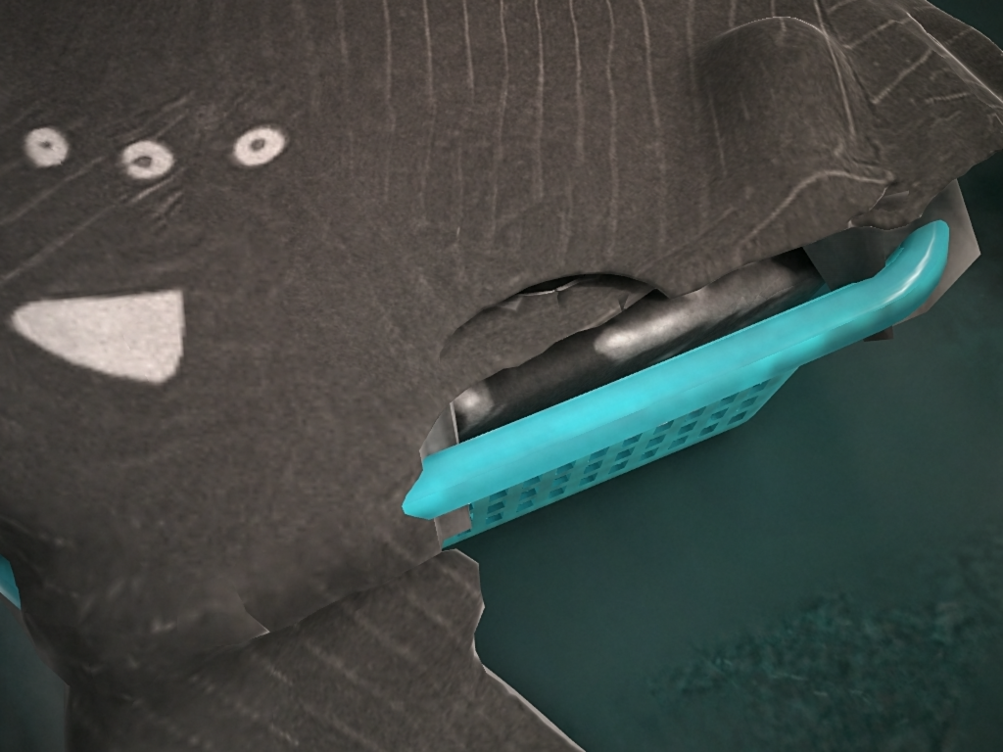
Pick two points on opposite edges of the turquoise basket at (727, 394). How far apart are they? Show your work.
Actual size ≈ 14.6 cm
Opposite edges: (418, 516), (942, 274)
Apparent size = √((942 - 418)² + (516 - 274)²) = 577 px
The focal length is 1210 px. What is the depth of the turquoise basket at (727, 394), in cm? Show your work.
Depth = focal length · actual size / apparent size = 1210 · 14.6 / 577 = 30.6 cm
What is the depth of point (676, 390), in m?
0.29
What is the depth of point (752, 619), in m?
0.37
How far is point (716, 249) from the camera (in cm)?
29.7
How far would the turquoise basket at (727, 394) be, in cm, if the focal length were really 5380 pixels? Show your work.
Depth = focal length · actual size / apparent size = 5380 · 14.6 / 577 = 136.1 cm
